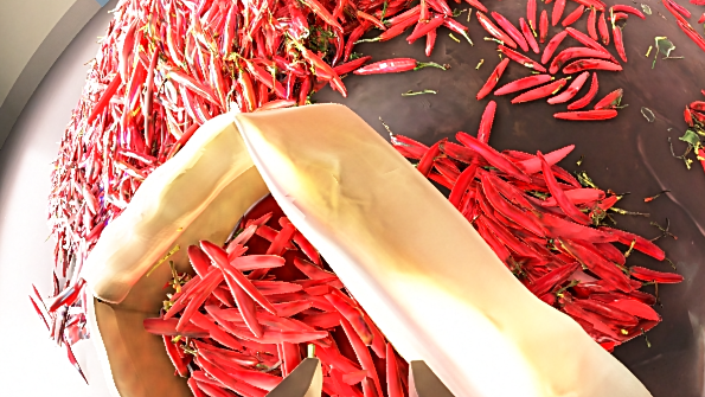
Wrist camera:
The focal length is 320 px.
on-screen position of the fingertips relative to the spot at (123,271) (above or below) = below
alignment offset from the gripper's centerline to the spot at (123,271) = left: 27 centimeters; down: 7 centimeters
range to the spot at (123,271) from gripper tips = 31 centimeters
